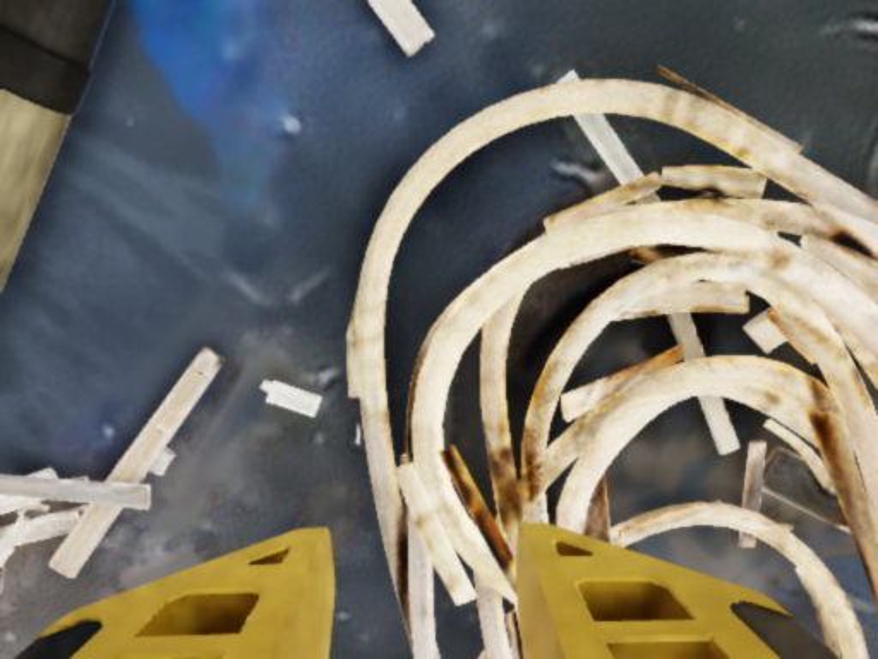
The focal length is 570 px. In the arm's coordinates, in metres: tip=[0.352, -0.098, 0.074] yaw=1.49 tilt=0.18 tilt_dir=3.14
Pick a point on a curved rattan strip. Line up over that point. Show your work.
Curved rattan strip: at (705, 235)
Spot straight below the gripper: (430, 424)
Offset right in the image ≈ 0.066 m
Offset up in the image ≈ 0.045 m
Image right, in the arm's axes = (cos(yaw), sin(yaw)) = (cos(1.49), sin(1.49)) = (0.081, 0.997)
Image up, in the arm's axes = (-sin(yaw), cos(yaw)) = (-0.997, 0.081)
Move = offset right · image right + offset up · image up = 0.066 · (0.081, 0.997) + 0.045 · (-0.997, 0.081) = (-0.040, 0.069) m
New position = tip + move = (0.352, -0.098) + (-0.040, 0.069) = (0.312, -0.029) m
Distance to move = √((-0.040)² + 0.069²) = 0.080 m
Lined up to begin with (within 0.02 m)? 0.080 ≥ 0.02, so no
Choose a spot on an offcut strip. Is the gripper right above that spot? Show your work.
Offcut strip: at (167, 416)
Spot straight below the gripper: (430, 424)
Offset right in the image ≈ -0.091 m
Offset up in the image ≈ -0.016 m
Image right, in the arm's axes = (cos(yaw), sin(yaw)) = (cos(1.49), sin(1.49)) = (0.081, 0.997)
Image up, in the arm's axes = (-sin(yaw), cos(yaw)) = (-0.997, 0.081)
Move = offset right · image right + offset up · image up = -0.091 · (0.081, 0.997) + (-0.016) · (-0.997, 0.081) = (0.009, -0.092) m
New position = tip + move = (0.352, -0.098) + (0.009, -0.092) = (0.361, -0.190) m
Distance to move = √(0.009² + (-0.092)²) = 0.092 m
Lined up (within 0.02 m)? 0.092 ≥ 0.02, so no
